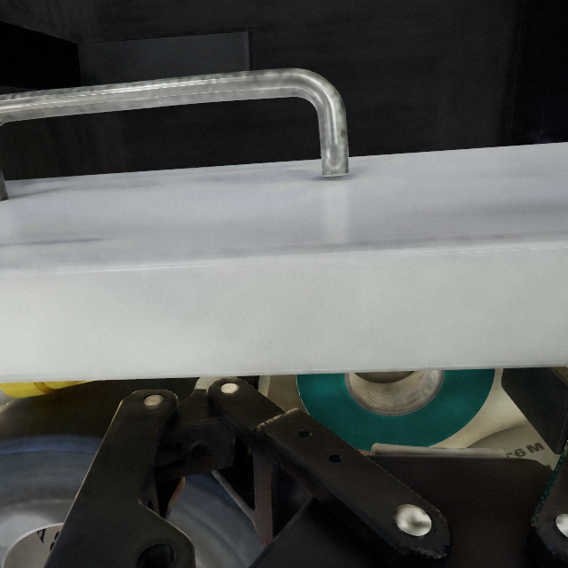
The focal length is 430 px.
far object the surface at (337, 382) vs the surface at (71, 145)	the surface at (71, 145)
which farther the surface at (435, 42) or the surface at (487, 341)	the surface at (435, 42)
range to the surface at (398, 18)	29 inches
